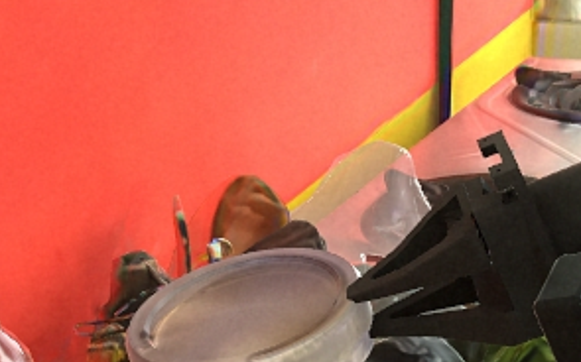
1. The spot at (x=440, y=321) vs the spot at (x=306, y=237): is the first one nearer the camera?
Yes
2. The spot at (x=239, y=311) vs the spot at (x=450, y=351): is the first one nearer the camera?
Yes
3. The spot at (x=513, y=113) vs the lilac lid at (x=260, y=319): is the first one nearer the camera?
No
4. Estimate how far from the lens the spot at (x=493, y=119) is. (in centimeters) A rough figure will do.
~152 cm
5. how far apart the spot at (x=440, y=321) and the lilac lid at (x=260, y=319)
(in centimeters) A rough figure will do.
~9 cm
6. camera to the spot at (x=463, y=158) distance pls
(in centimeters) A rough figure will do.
~139 cm
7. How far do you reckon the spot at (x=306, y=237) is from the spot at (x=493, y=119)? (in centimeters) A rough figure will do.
~64 cm
